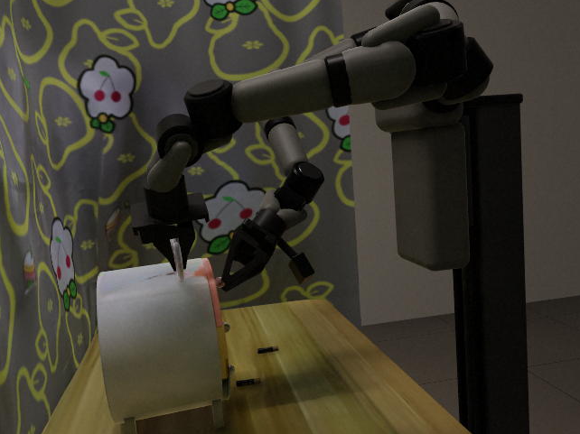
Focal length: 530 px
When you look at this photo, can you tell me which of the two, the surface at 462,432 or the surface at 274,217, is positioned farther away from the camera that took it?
the surface at 274,217
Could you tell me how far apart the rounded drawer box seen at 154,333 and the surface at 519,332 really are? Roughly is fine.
78 cm
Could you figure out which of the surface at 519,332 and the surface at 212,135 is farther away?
the surface at 519,332
